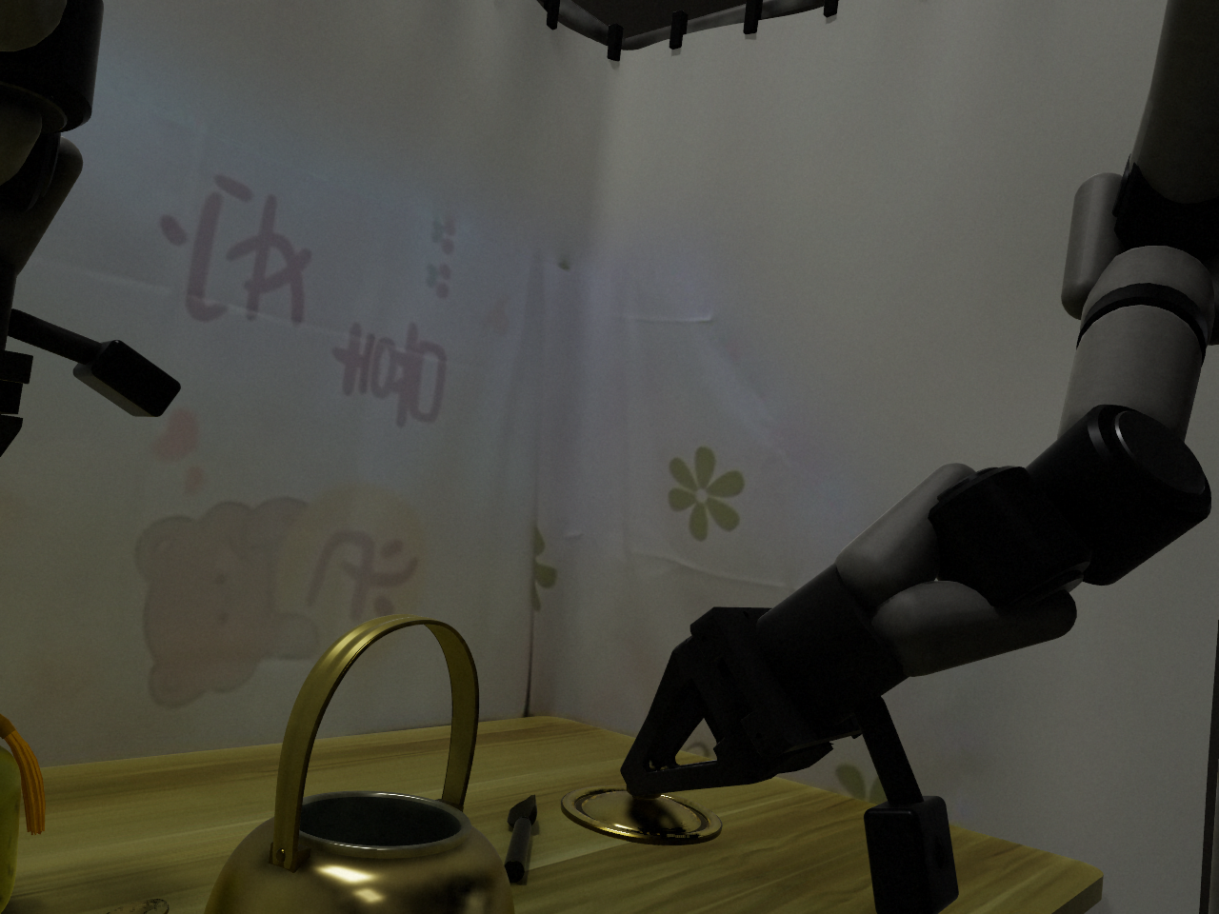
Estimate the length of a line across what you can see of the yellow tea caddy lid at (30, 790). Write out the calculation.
Actual size ≈ 5.8 cm
Opposite edges: (11, 721), (42, 831)
Size in pixels = √((42 − 11)² + (831 − 721)²) = 114 px
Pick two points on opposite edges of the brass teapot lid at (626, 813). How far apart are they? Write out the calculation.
Actual size ≈ 7.7 cm
Opposite edges: (560, 801), (721, 831)
Size in pixels = √((721 − 560)² + (831 − 801)²) = 164 px
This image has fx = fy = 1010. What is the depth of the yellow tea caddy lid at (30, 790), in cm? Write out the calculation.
Distance from the camera = focal length × actual size ÷ size in pixels = 1010 × 5.8 ÷ 114 = 51.4 cm
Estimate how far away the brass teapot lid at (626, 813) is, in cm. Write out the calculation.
Distance from the camera = focal length × actual size ÷ size in pixels = 1010 × 7.7 ÷ 164 = 47.4 cm
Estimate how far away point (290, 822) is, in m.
0.383
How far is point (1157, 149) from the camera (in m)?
0.585
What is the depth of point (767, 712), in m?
0.402
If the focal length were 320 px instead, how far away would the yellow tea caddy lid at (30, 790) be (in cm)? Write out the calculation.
Distance from the camera = focal length × actual size ÷ size in pixels = 320 × 5.8 ÷ 114 = 16.3 cm
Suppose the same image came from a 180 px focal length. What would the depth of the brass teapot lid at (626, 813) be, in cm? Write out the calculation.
Distance from the camera = focal length × actual size ÷ size in pixels = 180 × 7.7 ÷ 164 = 8.5 cm
